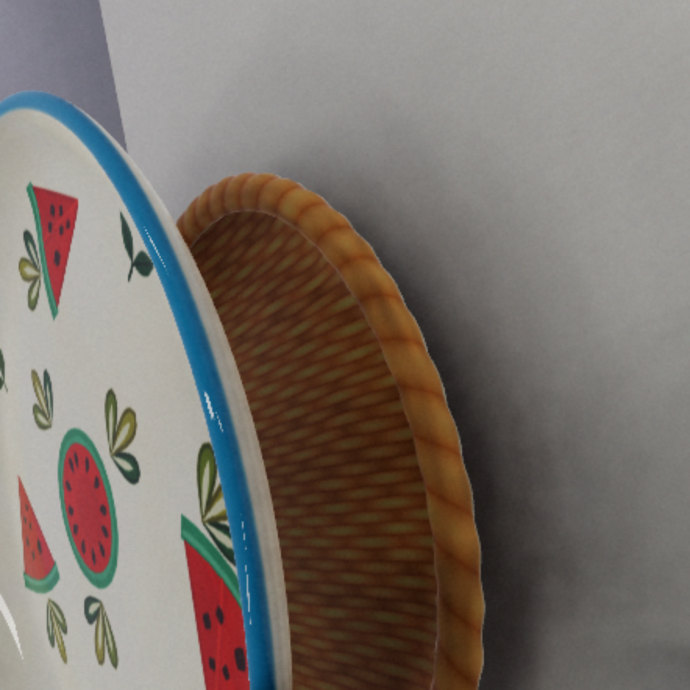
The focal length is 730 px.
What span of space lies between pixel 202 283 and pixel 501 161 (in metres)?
0.071

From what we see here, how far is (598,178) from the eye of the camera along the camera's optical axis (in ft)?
0.434

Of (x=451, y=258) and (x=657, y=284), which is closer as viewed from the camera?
(x=657, y=284)

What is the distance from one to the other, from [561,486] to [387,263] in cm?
6.9

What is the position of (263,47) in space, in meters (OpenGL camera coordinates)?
(-0.026, 0.093, -0.226)

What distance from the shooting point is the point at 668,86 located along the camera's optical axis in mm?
120

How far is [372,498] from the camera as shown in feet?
0.589

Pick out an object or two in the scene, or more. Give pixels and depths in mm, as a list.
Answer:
- white plate [46,239]: 186 mm

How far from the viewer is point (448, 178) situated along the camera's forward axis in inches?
6.43

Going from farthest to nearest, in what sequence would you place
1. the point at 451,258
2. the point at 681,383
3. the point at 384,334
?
the point at 451,258 > the point at 384,334 > the point at 681,383

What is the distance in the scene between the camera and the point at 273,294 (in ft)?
0.696

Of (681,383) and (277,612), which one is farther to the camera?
(681,383)

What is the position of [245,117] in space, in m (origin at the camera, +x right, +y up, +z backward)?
(-0.033, 0.075, -0.239)

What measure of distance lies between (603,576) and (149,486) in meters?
0.091

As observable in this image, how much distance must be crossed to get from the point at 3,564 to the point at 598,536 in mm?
202

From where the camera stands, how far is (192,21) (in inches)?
10.52

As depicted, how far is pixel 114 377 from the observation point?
0.525 feet

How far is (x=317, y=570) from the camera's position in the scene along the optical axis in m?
0.204
